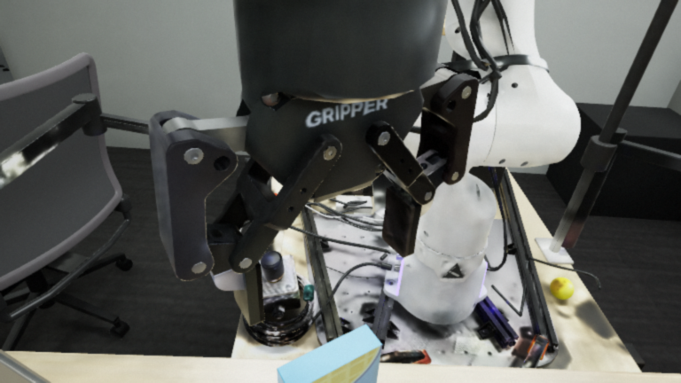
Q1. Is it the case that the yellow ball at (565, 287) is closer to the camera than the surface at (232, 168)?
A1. no

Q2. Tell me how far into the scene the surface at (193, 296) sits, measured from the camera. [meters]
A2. about 1.785 metres

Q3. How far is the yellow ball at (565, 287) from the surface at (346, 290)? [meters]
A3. about 0.413 metres

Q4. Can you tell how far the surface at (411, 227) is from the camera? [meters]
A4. about 0.227 metres

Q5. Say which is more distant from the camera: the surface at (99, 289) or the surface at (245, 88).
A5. the surface at (99, 289)

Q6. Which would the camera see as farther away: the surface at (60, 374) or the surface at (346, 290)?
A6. the surface at (346, 290)

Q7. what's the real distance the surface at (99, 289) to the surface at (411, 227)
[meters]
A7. about 1.943 metres

